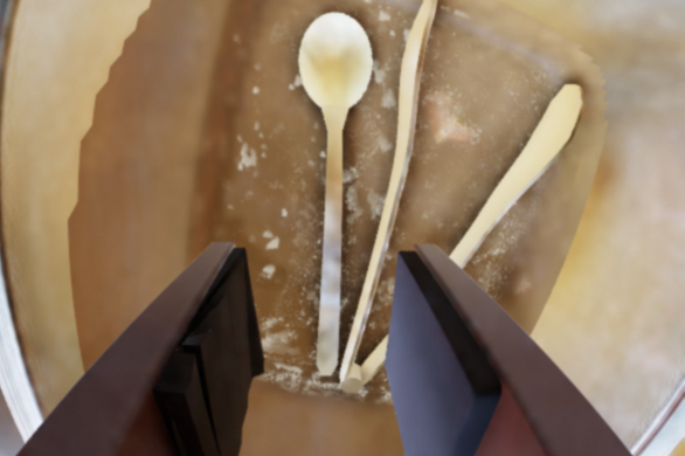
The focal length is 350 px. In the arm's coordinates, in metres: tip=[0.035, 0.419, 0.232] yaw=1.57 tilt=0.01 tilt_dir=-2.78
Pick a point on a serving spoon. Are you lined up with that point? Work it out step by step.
Serving spoon: at (325, 63)
Where the gripper would land: (321, 184)
Error right in the image ≈ 0.002 m
Error up in the image ≈ 0.071 m
Image right, in the arm's axes = (cos(yaw), sin(yaw)) = (cos(1.57), sin(1.57)) = (0.001, 1.000)
Image up, in the arm's axes = (-sin(yaw), cos(yaw)) = (-1.000, 0.001)
Move = error right × image right + error up × image up = 0.002 × (0.001, 1.000) + 0.071 × (-1.000, 0.001) = (-0.071, 0.002) m
Target = tip + move = (0.035, 0.419) + (-0.071, 0.002) = (-0.036, 0.421) m
Distance to move = √((-0.071)² + 0.002²) = 0.071 m
Lined up (within 0.02 m)? 0.071 ≥ 0.02, so no
